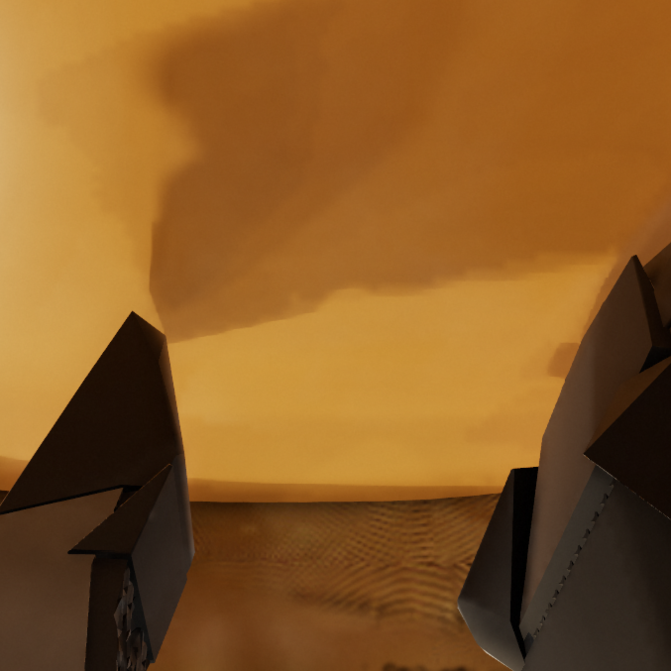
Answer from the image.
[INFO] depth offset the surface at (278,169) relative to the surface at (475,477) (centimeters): -11.4
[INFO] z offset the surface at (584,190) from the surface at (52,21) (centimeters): 2.2
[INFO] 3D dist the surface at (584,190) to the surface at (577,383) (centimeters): 2.3
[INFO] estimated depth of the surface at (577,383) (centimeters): 8.7
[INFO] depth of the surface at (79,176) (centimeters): 6.7
